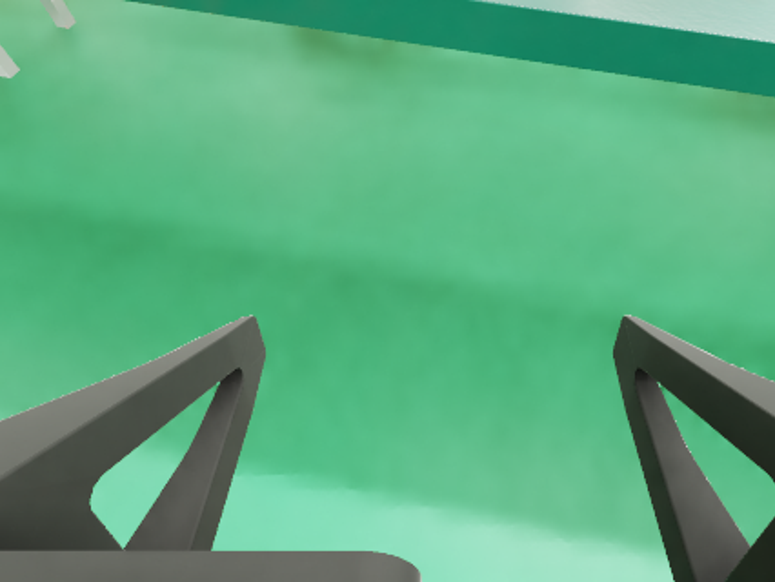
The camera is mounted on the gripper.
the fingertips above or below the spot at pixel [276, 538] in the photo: Above.
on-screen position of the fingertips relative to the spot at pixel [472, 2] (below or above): Below.
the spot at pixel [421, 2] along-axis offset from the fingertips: 15.6 cm.
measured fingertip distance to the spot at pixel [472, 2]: 16.8 cm.
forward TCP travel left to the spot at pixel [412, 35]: 16.3 cm.
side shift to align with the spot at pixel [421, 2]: 0.9 cm to the left.
